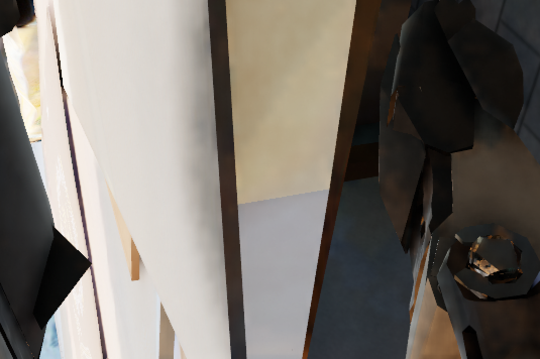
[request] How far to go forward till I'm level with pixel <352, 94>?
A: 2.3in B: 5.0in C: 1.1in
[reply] B
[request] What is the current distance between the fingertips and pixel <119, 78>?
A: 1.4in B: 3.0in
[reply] B
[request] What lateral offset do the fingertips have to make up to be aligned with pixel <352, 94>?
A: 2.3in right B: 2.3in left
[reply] A
